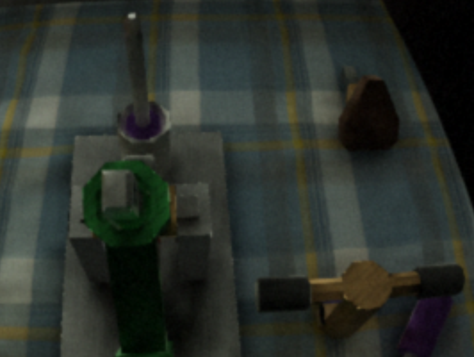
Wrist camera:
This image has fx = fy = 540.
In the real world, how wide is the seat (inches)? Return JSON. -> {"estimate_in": 1.2}
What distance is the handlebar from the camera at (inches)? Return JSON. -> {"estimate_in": 8.4}
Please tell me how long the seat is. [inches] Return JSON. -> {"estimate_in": 1.8}
